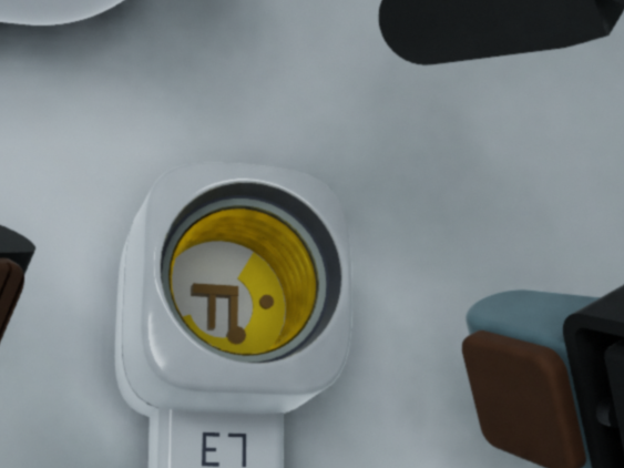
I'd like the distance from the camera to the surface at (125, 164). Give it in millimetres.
211 millimetres

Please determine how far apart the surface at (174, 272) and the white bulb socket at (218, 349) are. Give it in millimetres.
28 millimetres

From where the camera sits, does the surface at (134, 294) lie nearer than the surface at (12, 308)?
nope

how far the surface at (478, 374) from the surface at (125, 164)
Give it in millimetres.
98 millimetres

